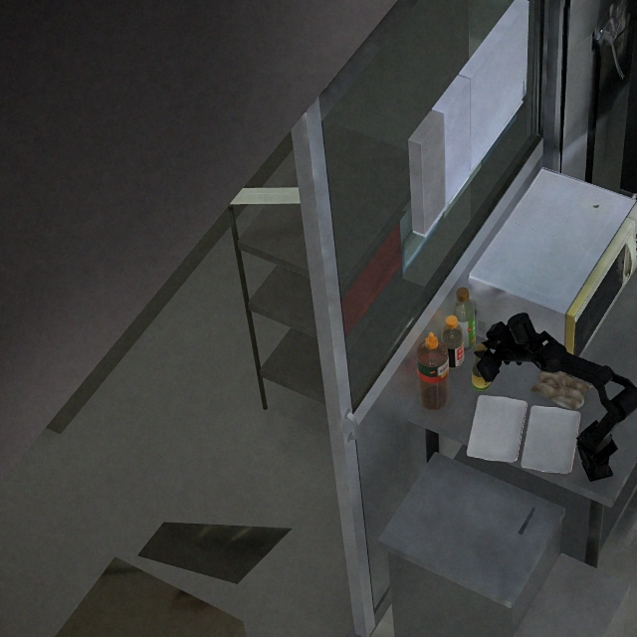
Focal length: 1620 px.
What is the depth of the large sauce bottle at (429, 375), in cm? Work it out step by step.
Real span ≈ 8.1 cm
Edge pixels: (418, 377), (448, 374)
Apparent span = √((448 - 418)² + (377 - 374)²) = 30 px
Depth = focal length · real span / apparent span = 1620 · 8.1 / 30 = 437.4 cm
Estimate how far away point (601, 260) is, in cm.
434.4
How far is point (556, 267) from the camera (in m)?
4.338
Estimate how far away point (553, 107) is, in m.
4.544
